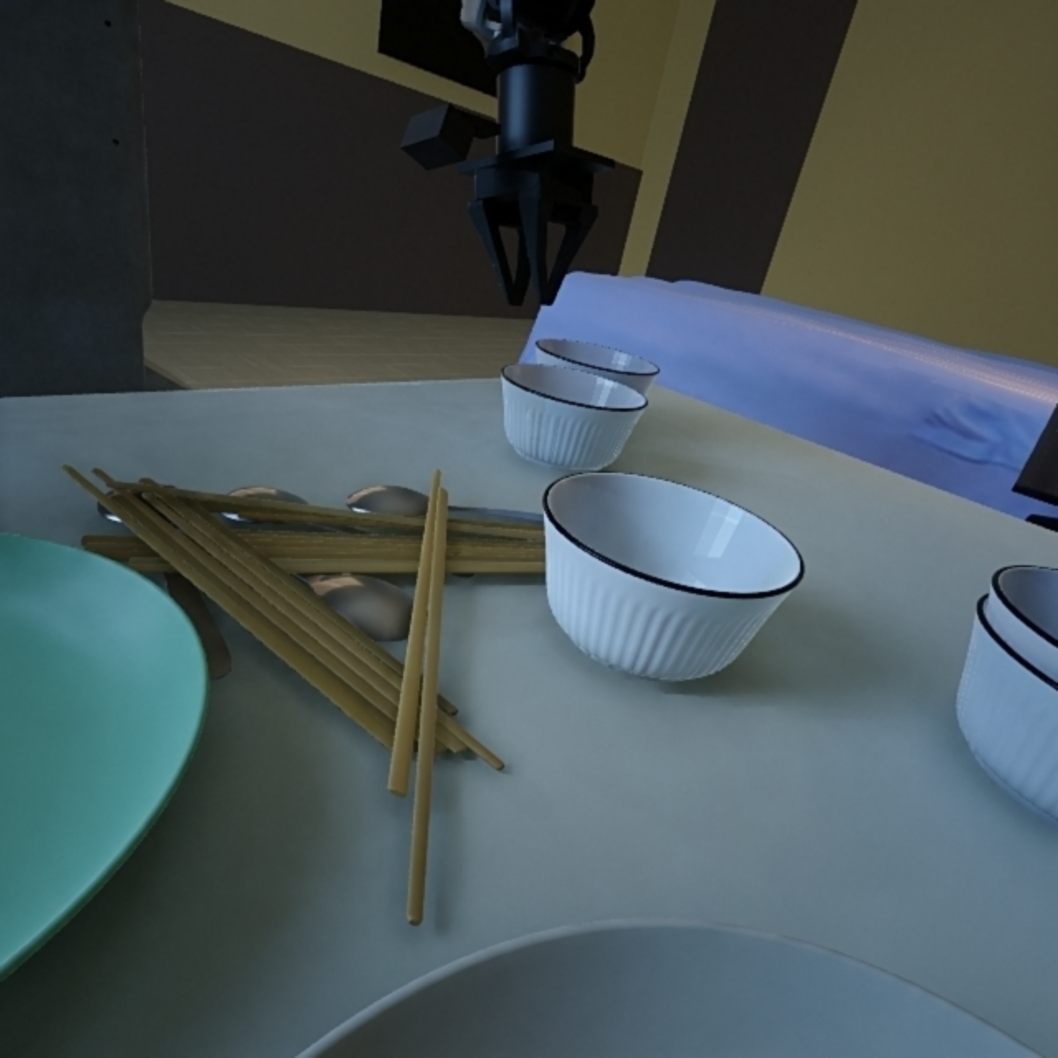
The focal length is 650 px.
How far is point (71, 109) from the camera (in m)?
0.48
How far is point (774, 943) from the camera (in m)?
0.11
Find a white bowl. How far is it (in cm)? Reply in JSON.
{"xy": [556, 410], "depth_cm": 44.7}
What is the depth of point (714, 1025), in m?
0.11
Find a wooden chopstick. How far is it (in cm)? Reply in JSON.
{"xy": [215, 524], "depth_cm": 29.1}
